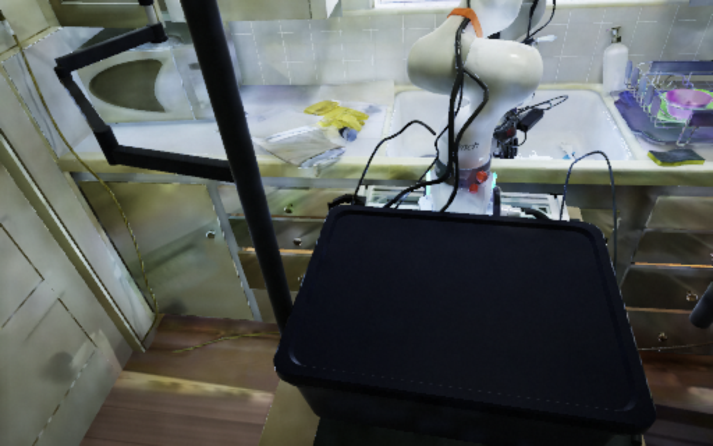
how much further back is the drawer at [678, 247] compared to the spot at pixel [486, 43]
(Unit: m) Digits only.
0.56
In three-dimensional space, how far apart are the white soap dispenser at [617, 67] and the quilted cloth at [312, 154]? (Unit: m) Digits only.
1.05
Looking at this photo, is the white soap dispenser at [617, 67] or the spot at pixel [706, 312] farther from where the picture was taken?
white soap dispenser at [617, 67]
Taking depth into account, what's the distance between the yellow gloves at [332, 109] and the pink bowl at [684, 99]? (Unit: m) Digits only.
1.06
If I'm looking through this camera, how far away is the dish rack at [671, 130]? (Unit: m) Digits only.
1.37
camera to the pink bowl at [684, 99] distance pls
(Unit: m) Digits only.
1.32
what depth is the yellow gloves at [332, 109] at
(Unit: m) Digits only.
1.58
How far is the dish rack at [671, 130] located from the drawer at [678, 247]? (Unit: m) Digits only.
0.35
